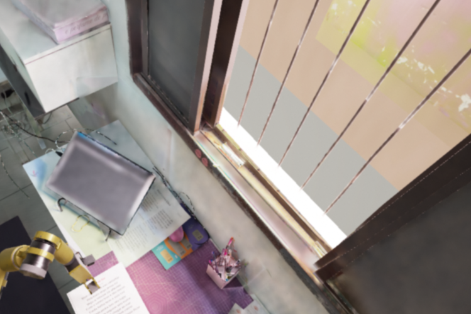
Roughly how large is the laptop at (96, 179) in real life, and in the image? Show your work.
Real size: about 36.7 cm
Edge pixels: (60, 158), (140, 206)
Size in pixels = sqrt((140 - 60)^2 + (206 - 158)^2) = 93 px
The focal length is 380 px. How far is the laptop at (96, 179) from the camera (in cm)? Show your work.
Depth = focal length * real size / size in pixels = 380 * 36.7 / 93 = 150.0 cm
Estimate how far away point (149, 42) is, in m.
1.14
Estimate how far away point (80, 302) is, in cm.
127.1
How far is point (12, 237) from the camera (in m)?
2.11
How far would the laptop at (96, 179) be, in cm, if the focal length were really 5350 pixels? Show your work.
Depth = focal length * real size / size in pixels = 5350 * 36.7 / 93 = 2111.2 cm
